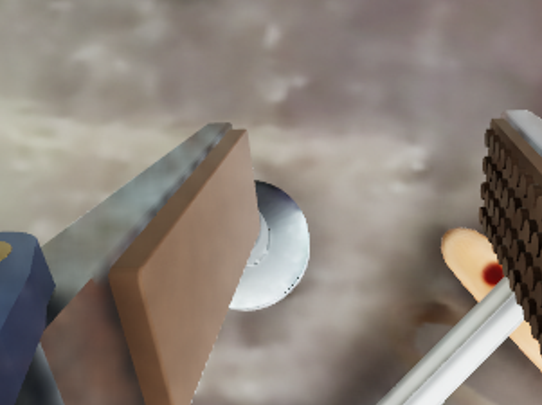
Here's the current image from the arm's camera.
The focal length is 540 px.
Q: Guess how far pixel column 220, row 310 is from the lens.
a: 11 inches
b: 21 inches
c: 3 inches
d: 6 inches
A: c
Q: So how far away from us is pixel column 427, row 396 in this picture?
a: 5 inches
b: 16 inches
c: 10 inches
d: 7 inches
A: a
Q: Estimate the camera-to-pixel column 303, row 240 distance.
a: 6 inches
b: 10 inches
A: a
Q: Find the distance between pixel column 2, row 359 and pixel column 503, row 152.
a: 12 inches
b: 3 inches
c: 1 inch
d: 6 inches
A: b
